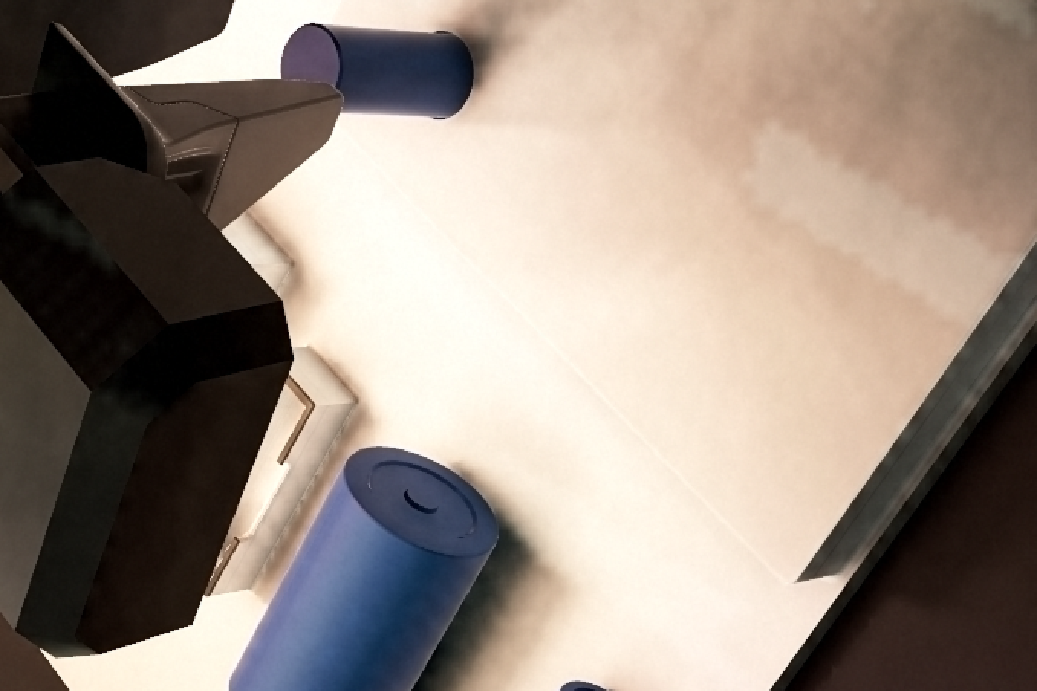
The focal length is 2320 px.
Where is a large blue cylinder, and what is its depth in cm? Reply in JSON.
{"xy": [328, 685], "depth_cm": 45.0}
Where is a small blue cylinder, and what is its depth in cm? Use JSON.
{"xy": [404, 81], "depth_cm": 42.6}
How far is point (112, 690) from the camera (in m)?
0.539
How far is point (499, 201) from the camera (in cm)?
43.6
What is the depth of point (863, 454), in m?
0.386
